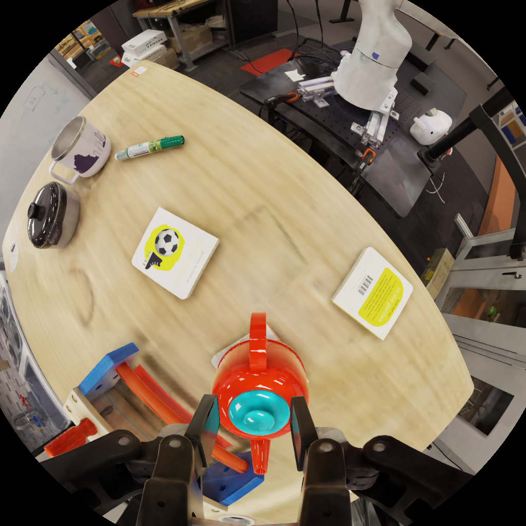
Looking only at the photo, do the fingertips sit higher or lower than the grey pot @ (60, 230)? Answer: lower
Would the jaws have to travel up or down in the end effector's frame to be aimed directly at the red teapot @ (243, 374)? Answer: down
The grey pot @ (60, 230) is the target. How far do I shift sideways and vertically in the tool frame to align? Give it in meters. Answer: 0.324 m to the left, 0.138 m up
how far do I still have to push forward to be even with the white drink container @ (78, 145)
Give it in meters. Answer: 0.085 m
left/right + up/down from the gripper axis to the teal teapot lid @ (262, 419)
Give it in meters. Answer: 0.004 m to the right, 0.050 m down
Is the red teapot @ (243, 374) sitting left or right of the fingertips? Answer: left
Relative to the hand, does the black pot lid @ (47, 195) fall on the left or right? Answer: left
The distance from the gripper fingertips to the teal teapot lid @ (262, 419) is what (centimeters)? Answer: 7.0 cm
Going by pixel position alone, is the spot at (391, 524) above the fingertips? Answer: no
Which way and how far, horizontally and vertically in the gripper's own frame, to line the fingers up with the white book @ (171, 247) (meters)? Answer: 0.114 m to the left, 0.108 m up
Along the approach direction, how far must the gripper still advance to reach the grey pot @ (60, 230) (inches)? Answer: 4.6 in
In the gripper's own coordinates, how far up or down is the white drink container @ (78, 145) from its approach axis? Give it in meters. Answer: 0.270 m up
